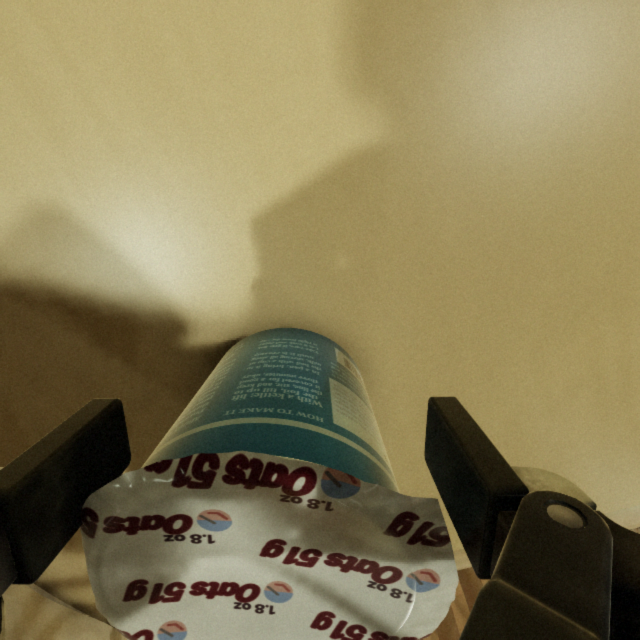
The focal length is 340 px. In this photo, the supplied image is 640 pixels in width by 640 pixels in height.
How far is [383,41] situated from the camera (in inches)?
4.26

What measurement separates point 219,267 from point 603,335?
0.547 feet

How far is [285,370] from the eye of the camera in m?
0.113

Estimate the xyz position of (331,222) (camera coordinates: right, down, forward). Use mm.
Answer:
(4, -37, 131)

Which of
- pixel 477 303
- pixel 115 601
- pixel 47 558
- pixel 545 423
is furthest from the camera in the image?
pixel 545 423

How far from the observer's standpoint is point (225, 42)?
0.109 metres

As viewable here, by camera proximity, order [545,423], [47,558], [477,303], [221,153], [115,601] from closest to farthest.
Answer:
1. [47,558]
2. [115,601]
3. [221,153]
4. [477,303]
5. [545,423]

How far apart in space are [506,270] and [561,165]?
0.131 feet

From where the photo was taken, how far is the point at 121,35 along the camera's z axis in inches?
4.27

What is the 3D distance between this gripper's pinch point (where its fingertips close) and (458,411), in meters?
0.053

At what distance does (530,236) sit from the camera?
0.133 m

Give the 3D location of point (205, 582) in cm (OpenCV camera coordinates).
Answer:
(-3.1, 7.1, 9.3)

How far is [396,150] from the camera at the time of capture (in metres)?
0.121

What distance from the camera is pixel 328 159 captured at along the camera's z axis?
0.122m

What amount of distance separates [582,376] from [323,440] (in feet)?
0.462

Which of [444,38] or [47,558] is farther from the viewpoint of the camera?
[444,38]

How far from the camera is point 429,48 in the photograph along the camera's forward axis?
109 mm

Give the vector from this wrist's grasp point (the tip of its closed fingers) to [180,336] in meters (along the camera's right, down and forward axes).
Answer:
(-0.050, -0.021, 0.041)

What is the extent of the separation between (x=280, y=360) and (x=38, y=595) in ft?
0.855

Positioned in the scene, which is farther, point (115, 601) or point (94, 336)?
point (94, 336)

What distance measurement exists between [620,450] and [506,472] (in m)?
0.167

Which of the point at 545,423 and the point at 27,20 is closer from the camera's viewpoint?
the point at 27,20

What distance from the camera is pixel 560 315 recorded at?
14.6cm

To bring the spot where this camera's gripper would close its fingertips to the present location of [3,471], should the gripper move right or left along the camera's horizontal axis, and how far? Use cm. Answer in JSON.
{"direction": "left", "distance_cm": 4.8}

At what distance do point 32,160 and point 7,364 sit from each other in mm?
96

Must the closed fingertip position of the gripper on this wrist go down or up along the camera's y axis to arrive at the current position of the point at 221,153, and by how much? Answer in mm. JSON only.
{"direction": "up", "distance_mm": 87}

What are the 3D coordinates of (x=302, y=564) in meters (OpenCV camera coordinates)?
(-0.005, 0.063, 0.089)
